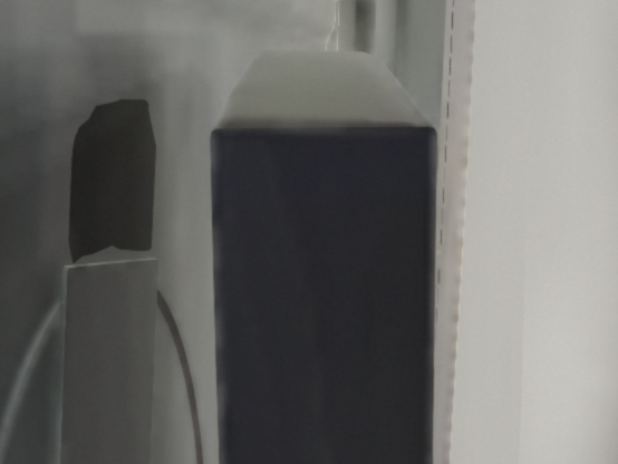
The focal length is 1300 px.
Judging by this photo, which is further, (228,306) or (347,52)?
(347,52)

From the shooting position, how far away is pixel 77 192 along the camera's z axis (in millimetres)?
191

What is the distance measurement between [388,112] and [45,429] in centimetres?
9.0

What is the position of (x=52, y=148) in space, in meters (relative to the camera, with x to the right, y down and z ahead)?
(-0.036, -0.012, 0.185)

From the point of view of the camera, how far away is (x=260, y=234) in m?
0.116

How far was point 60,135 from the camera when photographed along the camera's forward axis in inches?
7.33

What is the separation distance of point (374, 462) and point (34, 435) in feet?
0.266

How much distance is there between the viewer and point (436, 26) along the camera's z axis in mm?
295

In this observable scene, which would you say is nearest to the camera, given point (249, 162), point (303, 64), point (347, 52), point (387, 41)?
point (249, 162)

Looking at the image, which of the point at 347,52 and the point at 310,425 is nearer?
the point at 310,425

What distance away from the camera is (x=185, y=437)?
0.223 meters

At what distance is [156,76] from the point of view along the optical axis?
206 mm

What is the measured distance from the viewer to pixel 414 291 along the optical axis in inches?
4.59

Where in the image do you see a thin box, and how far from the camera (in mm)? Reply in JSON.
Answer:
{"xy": [351, 280], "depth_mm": 116}

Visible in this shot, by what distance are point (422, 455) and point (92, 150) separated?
91 mm

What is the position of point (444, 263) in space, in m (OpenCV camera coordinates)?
(0.032, 0.008, 0.308)

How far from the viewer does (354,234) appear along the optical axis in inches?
4.55

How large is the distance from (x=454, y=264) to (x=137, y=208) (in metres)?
0.125
